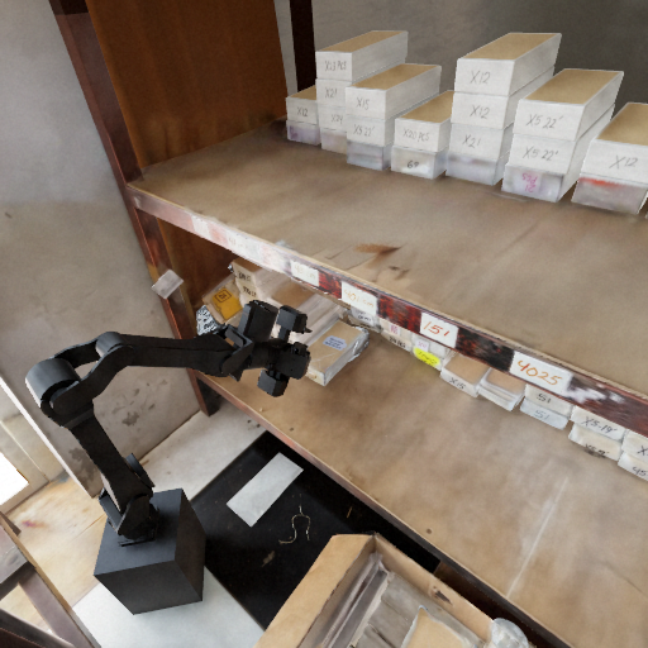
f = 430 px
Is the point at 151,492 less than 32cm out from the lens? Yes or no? no
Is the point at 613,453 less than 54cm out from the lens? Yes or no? no
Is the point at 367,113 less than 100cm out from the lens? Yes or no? yes
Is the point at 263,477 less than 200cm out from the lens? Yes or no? yes
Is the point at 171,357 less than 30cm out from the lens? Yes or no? no
